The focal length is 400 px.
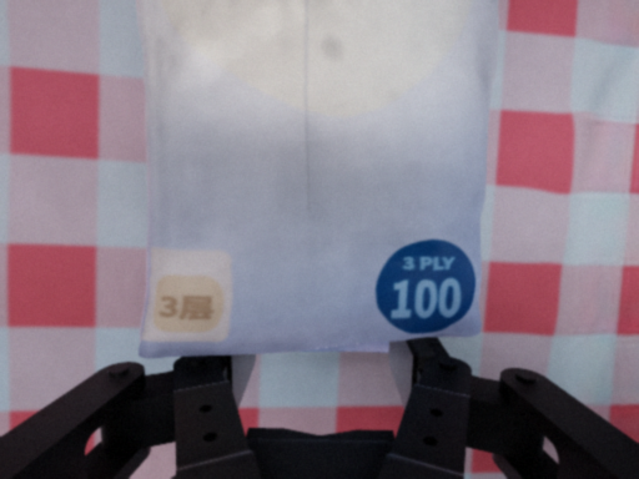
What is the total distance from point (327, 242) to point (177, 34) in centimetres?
6.3

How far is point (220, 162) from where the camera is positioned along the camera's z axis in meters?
0.100

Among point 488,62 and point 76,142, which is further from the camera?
point 76,142

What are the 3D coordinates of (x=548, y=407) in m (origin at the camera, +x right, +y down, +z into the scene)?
(0.052, 0.038, 0.090)

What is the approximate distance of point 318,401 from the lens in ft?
0.687

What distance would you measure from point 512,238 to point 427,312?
0.133 meters

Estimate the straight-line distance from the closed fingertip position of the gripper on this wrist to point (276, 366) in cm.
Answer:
6.6

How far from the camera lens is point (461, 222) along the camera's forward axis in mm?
110

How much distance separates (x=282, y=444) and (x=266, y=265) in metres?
0.042

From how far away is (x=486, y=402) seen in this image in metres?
0.101

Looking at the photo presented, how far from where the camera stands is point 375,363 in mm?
212

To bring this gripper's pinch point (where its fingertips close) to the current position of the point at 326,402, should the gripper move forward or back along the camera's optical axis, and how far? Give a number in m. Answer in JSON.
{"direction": "forward", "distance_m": 0.059}

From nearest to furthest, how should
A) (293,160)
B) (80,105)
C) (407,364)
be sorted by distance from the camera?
1. (293,160)
2. (407,364)
3. (80,105)

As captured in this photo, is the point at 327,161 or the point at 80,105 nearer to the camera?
the point at 327,161

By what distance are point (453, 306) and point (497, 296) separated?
0.125 metres

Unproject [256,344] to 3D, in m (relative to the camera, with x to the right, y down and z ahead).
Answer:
(-0.017, 0.028, 0.105)

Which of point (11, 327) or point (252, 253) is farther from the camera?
point (11, 327)

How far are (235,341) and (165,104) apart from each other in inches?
2.49

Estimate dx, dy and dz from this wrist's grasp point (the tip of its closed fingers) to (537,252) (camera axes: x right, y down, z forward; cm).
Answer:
(12.0, -3.1, 6.9)

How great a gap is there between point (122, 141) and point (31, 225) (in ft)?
0.189

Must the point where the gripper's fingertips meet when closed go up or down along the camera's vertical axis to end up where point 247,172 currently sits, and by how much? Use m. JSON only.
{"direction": "up", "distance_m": 0.055}

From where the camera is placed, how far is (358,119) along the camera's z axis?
0.329 ft

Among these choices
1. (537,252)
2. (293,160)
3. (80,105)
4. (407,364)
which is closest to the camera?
(293,160)

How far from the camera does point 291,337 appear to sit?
106 millimetres

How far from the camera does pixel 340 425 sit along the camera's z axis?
0.695 ft

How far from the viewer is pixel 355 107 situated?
0.328ft

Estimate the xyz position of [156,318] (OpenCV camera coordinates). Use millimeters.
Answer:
(-42, 20, 103)
